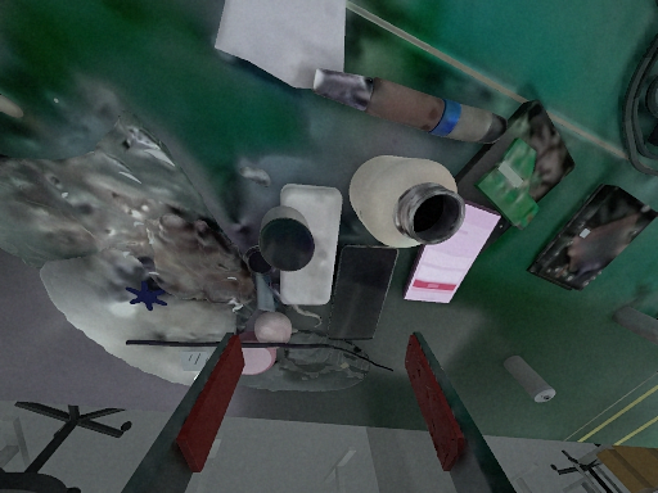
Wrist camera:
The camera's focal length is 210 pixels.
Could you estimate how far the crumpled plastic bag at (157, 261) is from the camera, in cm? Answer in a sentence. The distance from the camera to the crumpled plastic bag at (157, 261) is 22.8 cm.
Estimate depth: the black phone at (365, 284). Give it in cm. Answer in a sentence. The camera sees the black phone at (365, 284) at a depth of 29.3 cm.
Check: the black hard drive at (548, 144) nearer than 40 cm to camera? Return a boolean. True
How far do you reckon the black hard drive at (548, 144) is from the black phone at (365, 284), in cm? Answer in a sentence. The vector from the black hard drive at (548, 144) to the black phone at (365, 284) has a length of 25.9 cm.
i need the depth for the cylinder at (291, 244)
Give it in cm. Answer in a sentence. Measured from the camera, the cylinder at (291, 244) is 19.2 cm away.
